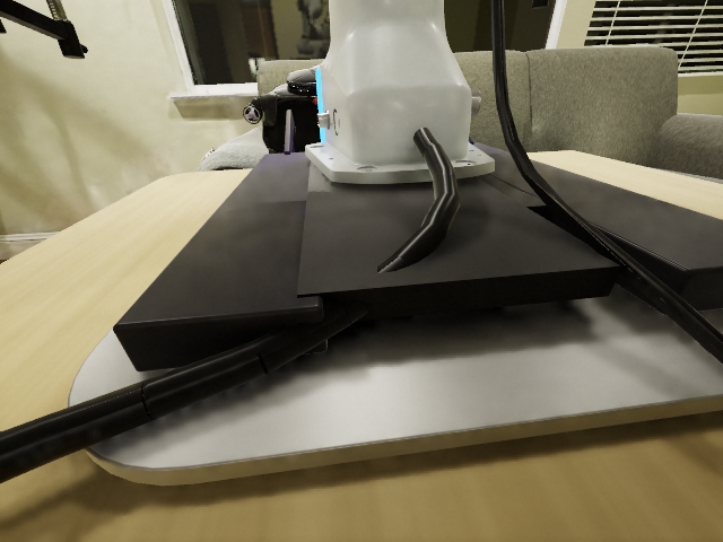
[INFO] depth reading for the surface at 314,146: 13.9 in
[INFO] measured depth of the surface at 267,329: 4.7 in
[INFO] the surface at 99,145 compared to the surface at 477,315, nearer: the surface at 477,315
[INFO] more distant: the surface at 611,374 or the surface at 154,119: the surface at 154,119
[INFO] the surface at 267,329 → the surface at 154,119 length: 78.0 in
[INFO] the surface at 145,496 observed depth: 3.6 in
